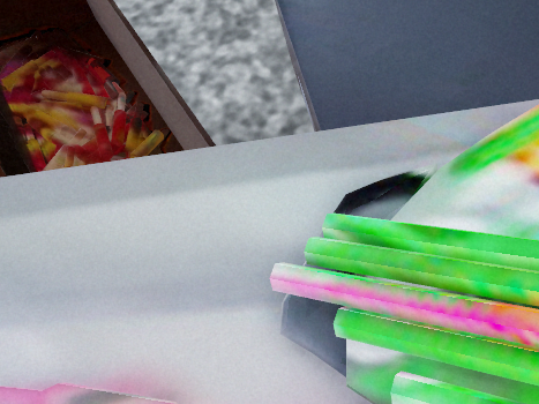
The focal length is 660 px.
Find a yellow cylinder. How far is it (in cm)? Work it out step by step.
Position in the image: (72, 98)
Opposite edges: (67, 96), (106, 103)
Size in pixels = √((106 − 67)² + (103 − 96)²) = 40 px
True size ≈ 4.6 cm
Depth = focal length × true size / size in pixels = 660 × 4.6 / 40 = 75.9 cm
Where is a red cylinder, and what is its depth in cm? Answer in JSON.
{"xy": [104, 139], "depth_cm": 73.6}
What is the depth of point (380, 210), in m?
0.263
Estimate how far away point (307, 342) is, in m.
0.249
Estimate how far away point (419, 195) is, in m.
0.257
